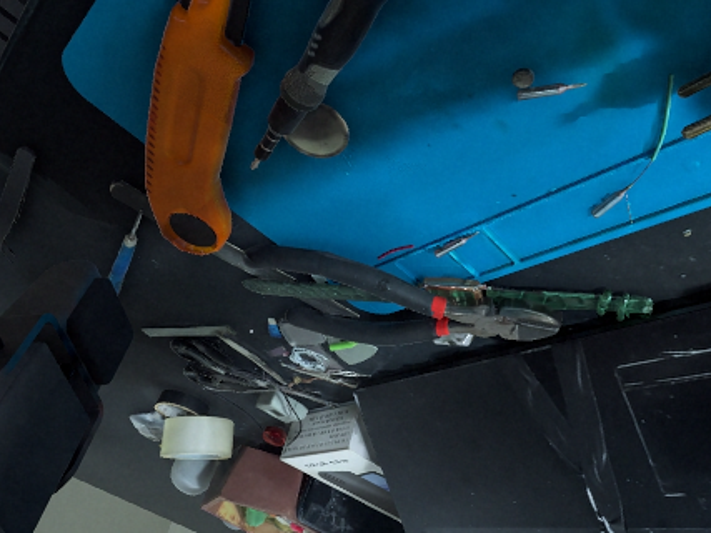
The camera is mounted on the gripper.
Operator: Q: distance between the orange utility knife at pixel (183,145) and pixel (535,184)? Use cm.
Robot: 14.1
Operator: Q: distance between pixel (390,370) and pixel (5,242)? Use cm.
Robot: 25.2
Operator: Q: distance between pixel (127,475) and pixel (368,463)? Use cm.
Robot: 50.8
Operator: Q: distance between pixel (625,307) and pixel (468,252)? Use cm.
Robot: 7.5
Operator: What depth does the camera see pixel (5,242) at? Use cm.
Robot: 38.6
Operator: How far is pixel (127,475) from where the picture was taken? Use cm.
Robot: 81.6
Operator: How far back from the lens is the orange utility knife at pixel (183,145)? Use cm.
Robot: 25.2
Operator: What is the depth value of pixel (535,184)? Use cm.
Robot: 23.8
